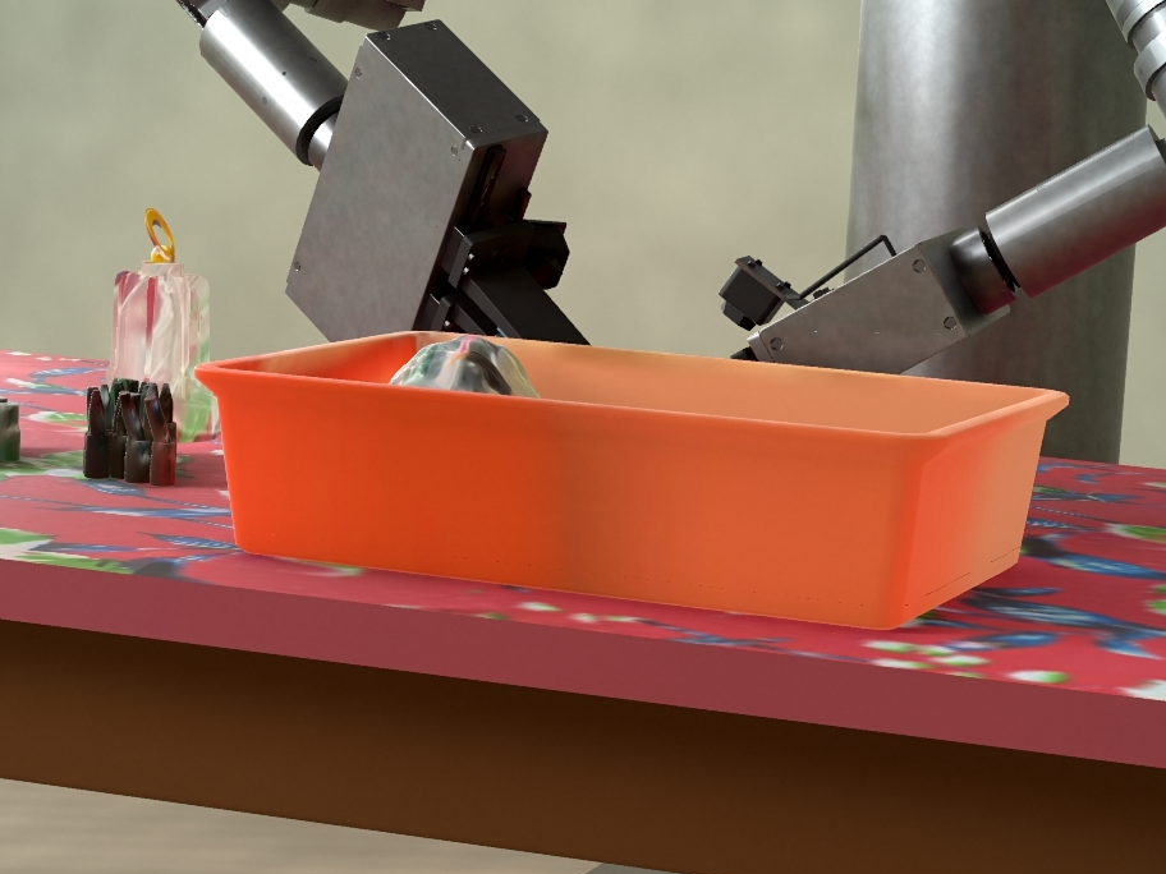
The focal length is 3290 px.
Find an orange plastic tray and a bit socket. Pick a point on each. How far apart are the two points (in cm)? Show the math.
Orange plastic tray: pixel (935, 516), depth ≈ 116.2 cm
Bit socket: pixel (133, 454), depth ≈ 137.5 cm
Gap across the image ≈ 32.9 cm
Depth gap = 137.5 − 116.2 = 21.3 cm
Distance = √(gap across the image² + depth gap²) = √(32.9² + 21.3²) = 39.2 cm
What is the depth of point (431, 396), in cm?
116.9
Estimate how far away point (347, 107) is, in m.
1.477
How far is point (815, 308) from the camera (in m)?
1.360
